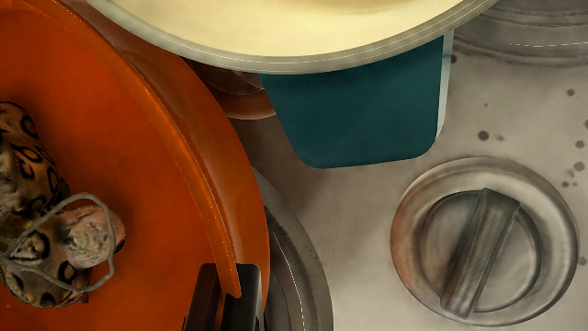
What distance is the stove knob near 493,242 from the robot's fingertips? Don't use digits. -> seventy-one millimetres
